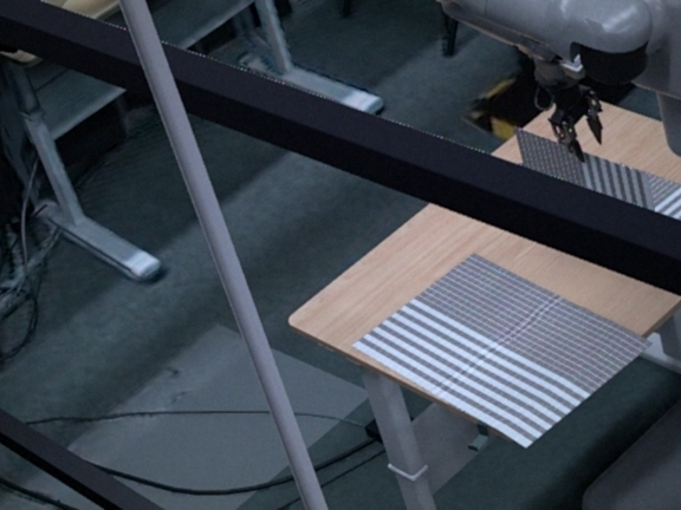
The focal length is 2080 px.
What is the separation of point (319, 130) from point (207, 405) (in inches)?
114.23

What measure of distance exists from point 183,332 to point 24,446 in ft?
6.003

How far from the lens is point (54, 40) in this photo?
2039 millimetres

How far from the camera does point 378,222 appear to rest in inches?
197.56

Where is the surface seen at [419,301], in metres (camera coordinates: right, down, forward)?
(0.141, 0.084, 3.734)

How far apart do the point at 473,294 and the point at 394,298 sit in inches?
5.89

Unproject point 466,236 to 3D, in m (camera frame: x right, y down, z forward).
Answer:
(0.233, -0.034, 3.854)

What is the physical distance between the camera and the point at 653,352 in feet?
14.326

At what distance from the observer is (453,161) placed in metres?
1.701

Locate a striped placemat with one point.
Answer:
(544,337)

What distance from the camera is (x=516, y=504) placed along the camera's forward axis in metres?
4.160

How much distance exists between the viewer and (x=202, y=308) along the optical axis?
4925 mm

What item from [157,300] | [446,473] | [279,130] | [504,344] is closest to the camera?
[279,130]

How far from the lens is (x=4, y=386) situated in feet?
16.015

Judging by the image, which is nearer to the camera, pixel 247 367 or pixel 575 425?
pixel 575 425

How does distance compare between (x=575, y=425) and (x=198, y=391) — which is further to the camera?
(x=198, y=391)

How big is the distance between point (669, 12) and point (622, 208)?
1416 millimetres

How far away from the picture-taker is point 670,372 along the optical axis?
434.8 cm
